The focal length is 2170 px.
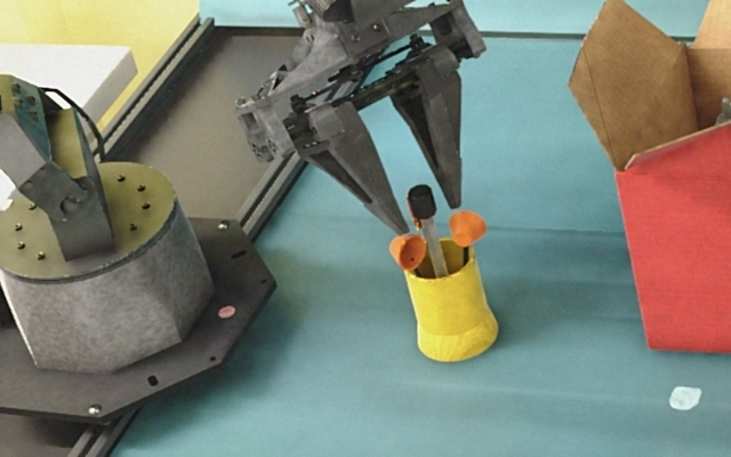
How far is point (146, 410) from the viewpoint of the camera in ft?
4.577

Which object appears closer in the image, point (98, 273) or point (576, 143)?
point (98, 273)

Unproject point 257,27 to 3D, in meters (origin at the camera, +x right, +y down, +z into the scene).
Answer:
(-0.089, -0.165, 1.789)

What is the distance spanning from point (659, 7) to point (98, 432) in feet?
1.766

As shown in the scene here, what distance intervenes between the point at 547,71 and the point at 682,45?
0.897 ft

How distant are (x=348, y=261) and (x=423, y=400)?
168mm

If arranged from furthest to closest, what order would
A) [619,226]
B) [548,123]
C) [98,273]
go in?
[548,123] > [619,226] > [98,273]

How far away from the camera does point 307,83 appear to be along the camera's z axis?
1274 mm

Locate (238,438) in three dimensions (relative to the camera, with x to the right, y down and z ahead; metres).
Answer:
(-0.079, 0.131, 1.355)

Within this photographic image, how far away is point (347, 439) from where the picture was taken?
1.331 meters

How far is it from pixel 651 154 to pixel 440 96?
0.148 m

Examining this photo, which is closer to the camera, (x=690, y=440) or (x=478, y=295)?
(x=690, y=440)

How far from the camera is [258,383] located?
1.395 m

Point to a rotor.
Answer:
(409,245)

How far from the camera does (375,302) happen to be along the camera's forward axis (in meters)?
1.437

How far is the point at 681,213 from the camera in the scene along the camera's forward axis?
49.57 inches

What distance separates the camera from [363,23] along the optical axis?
120.7 cm

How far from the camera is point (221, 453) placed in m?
1.347
